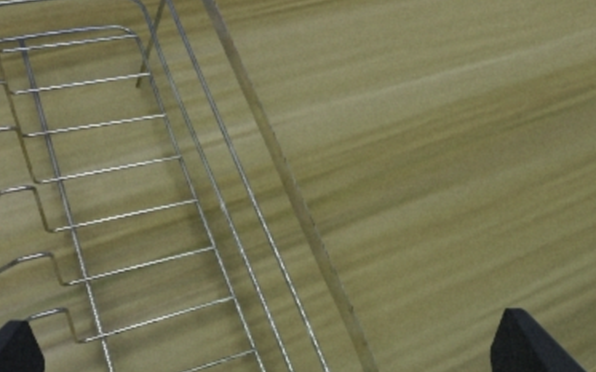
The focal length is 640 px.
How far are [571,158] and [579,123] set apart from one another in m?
0.038

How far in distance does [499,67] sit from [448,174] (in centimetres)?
12.3

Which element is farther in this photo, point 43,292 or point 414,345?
point 414,345

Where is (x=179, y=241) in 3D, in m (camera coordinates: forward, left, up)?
(0.361, 0.067, -0.032)

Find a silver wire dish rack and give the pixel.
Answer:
(266,130)

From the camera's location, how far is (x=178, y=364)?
320mm

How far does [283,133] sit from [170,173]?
80 mm

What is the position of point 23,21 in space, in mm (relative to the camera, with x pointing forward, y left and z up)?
(434, 184, 110)

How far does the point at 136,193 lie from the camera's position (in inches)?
14.70

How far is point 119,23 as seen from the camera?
45.0 centimetres

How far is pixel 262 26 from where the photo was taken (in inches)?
18.75

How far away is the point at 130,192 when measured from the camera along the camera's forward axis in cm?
37.3

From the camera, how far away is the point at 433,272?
1.252 ft

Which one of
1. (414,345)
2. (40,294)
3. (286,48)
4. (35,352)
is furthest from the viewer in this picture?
(286,48)

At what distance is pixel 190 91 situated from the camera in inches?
16.80

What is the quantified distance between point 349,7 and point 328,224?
0.665ft

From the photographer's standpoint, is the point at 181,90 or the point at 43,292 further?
the point at 181,90

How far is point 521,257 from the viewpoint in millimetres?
400
